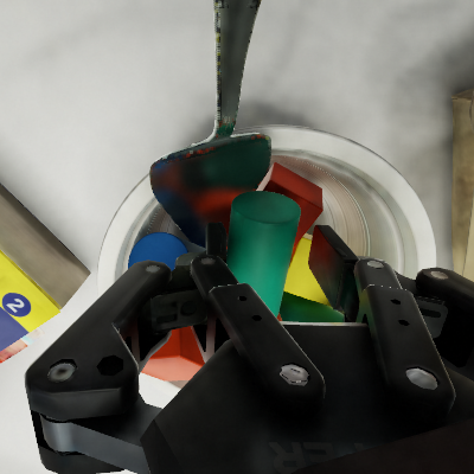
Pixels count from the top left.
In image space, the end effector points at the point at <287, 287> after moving down.
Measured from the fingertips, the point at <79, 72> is 126 mm away.
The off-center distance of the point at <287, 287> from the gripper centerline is 15 mm to the right.
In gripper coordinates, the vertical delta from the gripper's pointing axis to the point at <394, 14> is 95 mm up.
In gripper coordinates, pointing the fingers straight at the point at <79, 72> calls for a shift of 92 mm to the left and 70 mm up.
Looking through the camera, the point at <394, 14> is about 177 mm away.
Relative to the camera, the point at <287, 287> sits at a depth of 195 mm.
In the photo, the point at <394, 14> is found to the right of the gripper.
